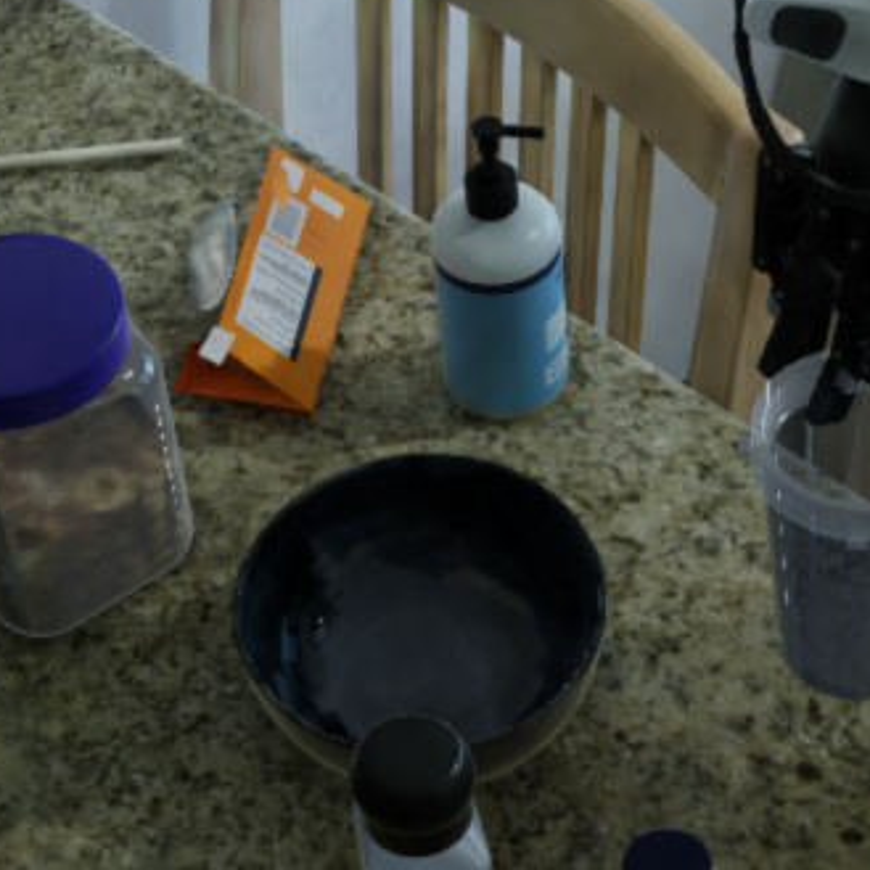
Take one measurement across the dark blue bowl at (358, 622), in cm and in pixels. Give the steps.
Actual span ≈ 18.1 cm
Opposite edges: (233, 608), (605, 623)
Span in the image = √((605 − 233)² + (623 − 608)²) = 372 px
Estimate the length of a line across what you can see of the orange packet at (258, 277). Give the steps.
Actual span ≈ 9.2 cm
Opposite edges: (187, 258), (343, 301)
Span in the image = √((343 − 187)² + (301 − 258)²) = 162 px
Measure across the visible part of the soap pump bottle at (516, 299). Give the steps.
Actual span ≈ 6.6 cm
Opposite edges: (436, 307), (562, 296)
Span in the image = √((562 − 436)² + (307 − 296)²) = 126 px
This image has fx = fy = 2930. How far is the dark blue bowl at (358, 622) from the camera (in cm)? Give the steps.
Depth = focal length × actual span / span in the image = 2930 × 18.1 / 372 = 142.6 cm
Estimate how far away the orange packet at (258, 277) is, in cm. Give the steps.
Depth = focal length × actual span / span in the image = 2930 × 9.2 / 162 = 166.4 cm
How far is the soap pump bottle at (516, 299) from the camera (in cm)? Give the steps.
Depth = focal length × actual span / span in the image = 2930 × 6.6 / 126 = 153.5 cm
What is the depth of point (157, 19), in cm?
198.9
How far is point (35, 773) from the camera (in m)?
1.456
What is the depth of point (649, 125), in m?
1.696
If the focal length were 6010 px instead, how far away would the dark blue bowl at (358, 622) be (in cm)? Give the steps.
Depth = focal length × actual span / span in the image = 6010 × 18.1 / 372 = 292.4 cm
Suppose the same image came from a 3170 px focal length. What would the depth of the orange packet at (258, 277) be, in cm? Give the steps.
Depth = focal length × actual span / span in the image = 3170 × 9.2 / 162 = 180.0 cm
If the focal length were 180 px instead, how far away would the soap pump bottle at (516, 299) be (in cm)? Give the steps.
Depth = focal length × actual span / span in the image = 180 × 6.6 / 126 = 9.4 cm
